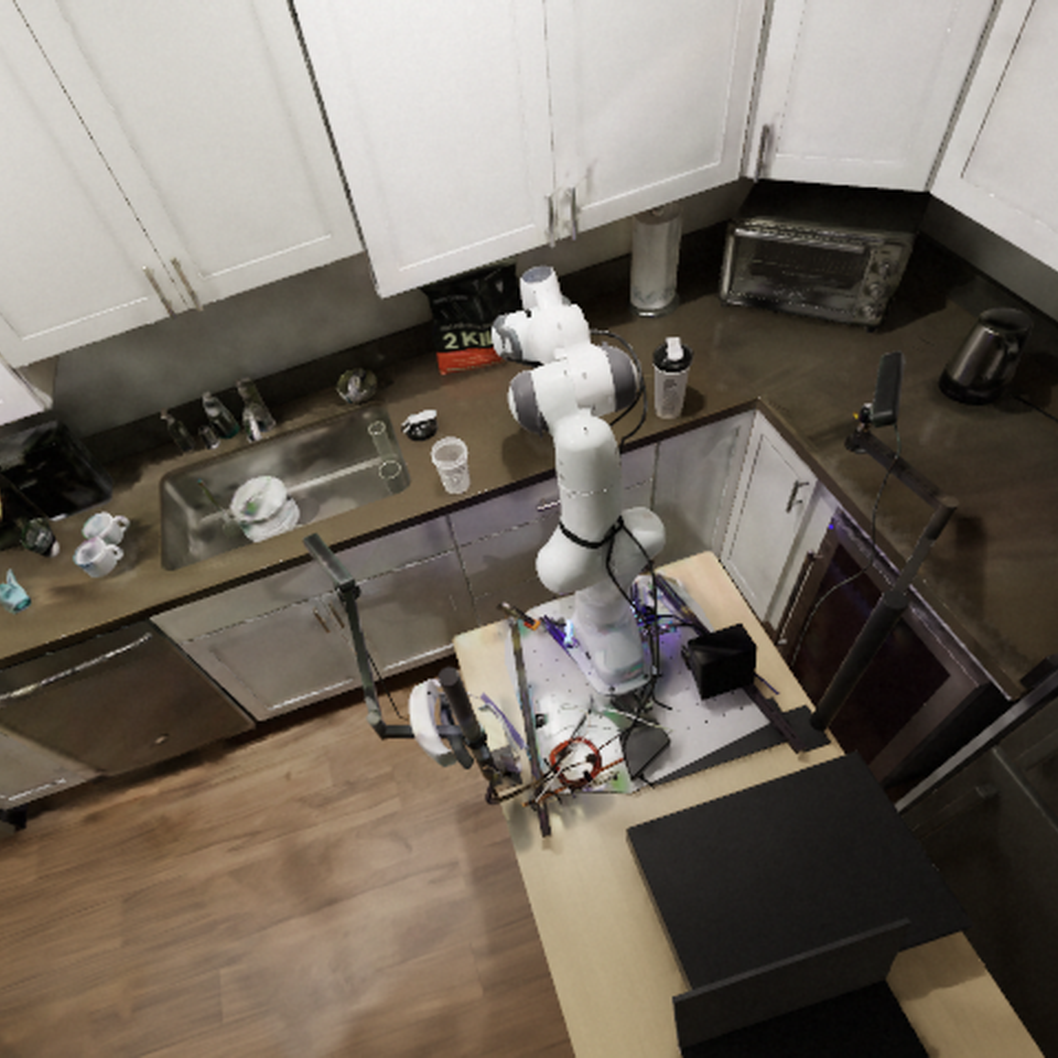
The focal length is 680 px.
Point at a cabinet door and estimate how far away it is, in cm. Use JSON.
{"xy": [437, 87], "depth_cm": 134.7}
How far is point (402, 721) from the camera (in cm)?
246.1
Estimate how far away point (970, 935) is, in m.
1.612
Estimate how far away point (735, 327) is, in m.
1.998
